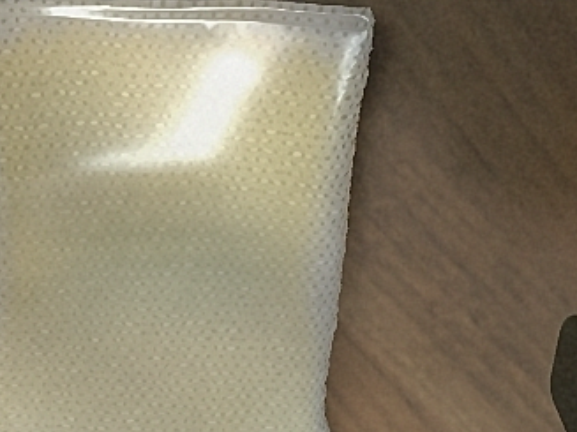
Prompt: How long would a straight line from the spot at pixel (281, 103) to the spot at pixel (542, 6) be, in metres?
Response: 0.056 metres

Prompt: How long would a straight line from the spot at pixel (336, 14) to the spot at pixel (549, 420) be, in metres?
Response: 0.115 metres

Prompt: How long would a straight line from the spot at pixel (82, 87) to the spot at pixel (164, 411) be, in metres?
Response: 0.072 metres

